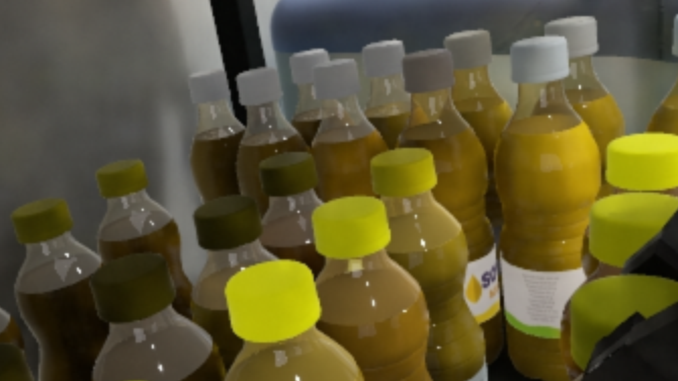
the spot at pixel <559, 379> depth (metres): 0.455
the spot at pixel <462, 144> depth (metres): 0.440
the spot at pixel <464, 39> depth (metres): 0.479
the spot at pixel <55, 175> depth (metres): 0.505
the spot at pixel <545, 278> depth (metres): 0.432
